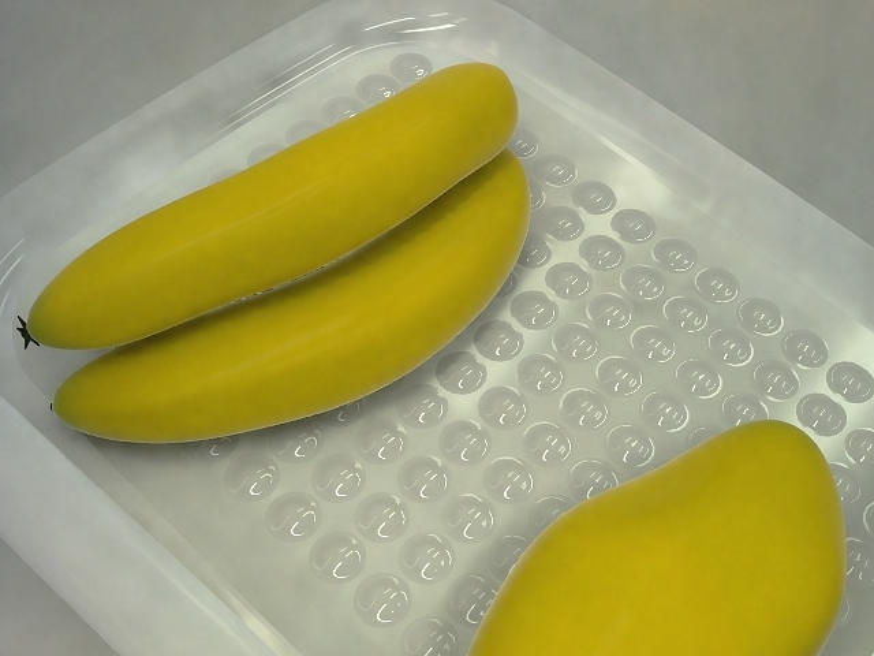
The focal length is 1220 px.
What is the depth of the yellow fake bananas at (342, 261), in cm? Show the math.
Real size ≈ 15.2 cm
Opposite edges: (49, 406), (525, 172)
Apparent size = √((525 − 49)² + (406 − 172)²) = 530 px
Distance = focal length × real size ÷ apparent size = 1220 × 15.2 ÷ 530 = 35.0 cm
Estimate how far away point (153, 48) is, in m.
0.390
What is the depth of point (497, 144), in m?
0.361
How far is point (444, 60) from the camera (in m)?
0.446
